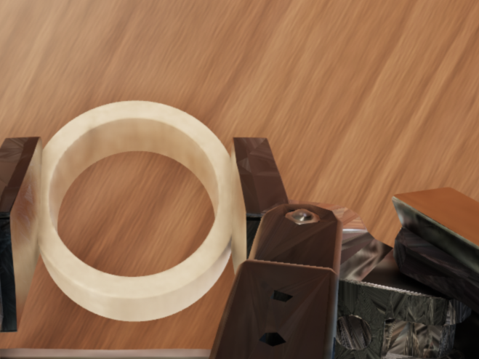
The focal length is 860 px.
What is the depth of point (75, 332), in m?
0.210
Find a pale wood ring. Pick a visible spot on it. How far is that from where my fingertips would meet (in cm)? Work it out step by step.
Where the fingertips would meet: pixel (136, 182), depth ≈ 17.1 cm
Pale wood ring: pixel (115, 126), depth ≈ 17.4 cm
Ahead = object depth − fingertip depth = 17.4 − 17.1 = 0.3 cm
Right of the fingertips ≈ -0.4 cm
Down from the fingertips ≈ -1.1 cm
Straight-line distance = √(ahead² + right² + down²) = √(0.3² + (-0.4)² + (-1.1)²) = 1.2 cm
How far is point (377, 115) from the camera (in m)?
0.214
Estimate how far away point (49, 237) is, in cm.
15.9
